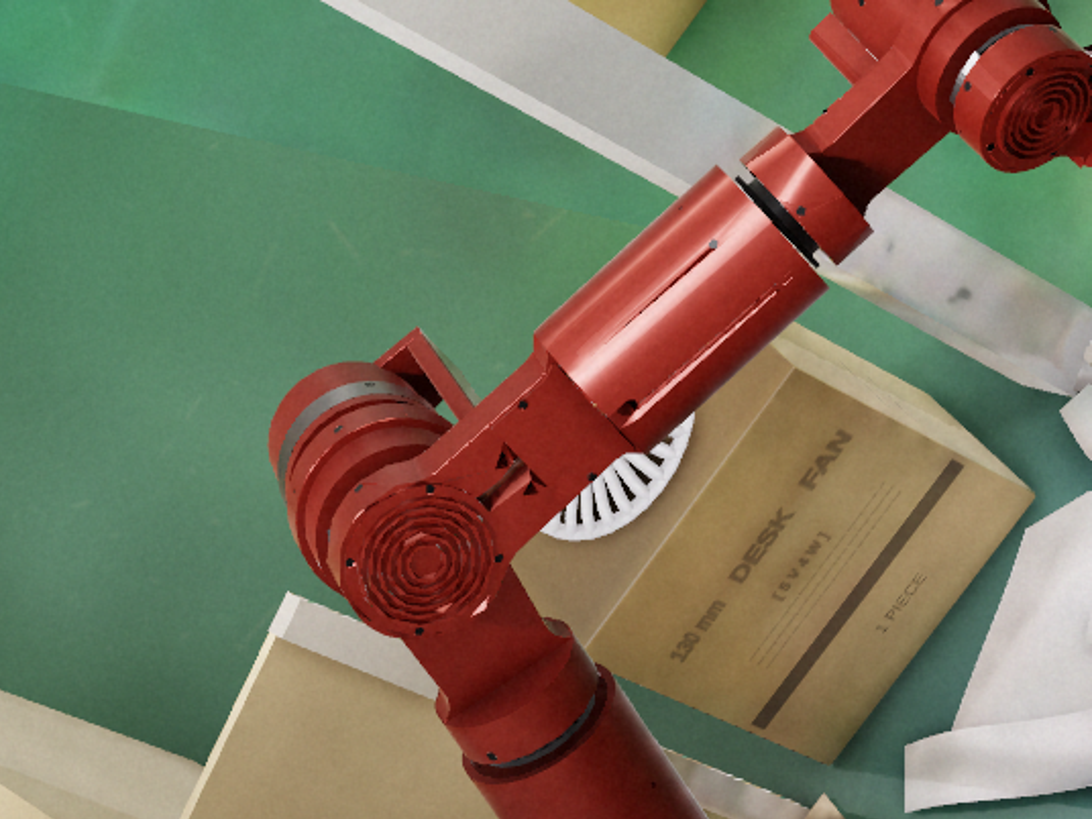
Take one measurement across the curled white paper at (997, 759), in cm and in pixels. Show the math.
Real size: about 3.8 cm
Edge pixels: (992, 725), (1003, 798)
Size in pixels = sqrt((1003 - 992)^2 + (798 - 725)^2) = 74 px
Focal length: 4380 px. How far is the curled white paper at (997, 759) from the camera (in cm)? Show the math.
Distance from the camera = focal length * real size / size in pixels = 4380 * 3.8 / 74 = 224.9 cm
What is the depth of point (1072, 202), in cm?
221.5
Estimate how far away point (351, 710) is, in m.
1.99
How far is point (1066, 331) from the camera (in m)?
2.16
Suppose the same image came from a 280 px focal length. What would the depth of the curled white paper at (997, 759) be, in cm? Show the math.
Distance from the camera = focal length * real size / size in pixels = 280 * 3.8 / 74 = 14.4 cm
